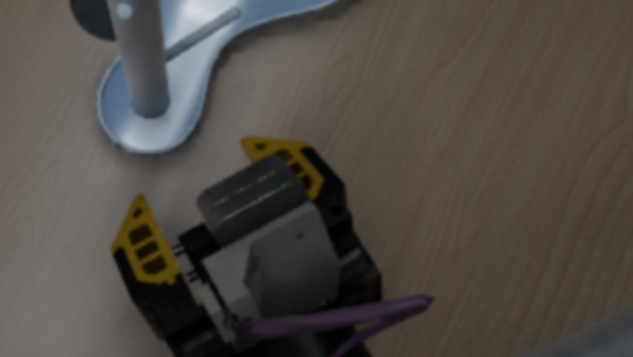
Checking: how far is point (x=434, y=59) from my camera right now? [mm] 673 millimetres
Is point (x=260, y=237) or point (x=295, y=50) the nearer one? point (x=260, y=237)
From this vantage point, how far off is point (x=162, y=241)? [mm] 551 millimetres
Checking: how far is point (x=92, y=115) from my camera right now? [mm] 648 millimetres
